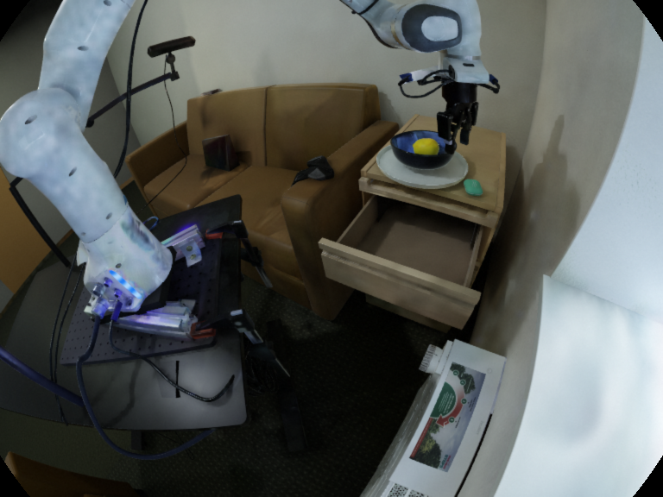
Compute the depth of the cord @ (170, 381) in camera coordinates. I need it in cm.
34 centimeters
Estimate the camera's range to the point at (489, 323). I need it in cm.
73 centimeters
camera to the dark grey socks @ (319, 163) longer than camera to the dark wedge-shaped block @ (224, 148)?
no
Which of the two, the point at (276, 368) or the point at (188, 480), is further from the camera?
the point at (188, 480)
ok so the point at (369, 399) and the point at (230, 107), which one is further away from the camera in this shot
the point at (230, 107)
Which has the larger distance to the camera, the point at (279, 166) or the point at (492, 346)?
the point at (279, 166)
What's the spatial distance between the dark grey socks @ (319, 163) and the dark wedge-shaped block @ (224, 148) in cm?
84 centimeters
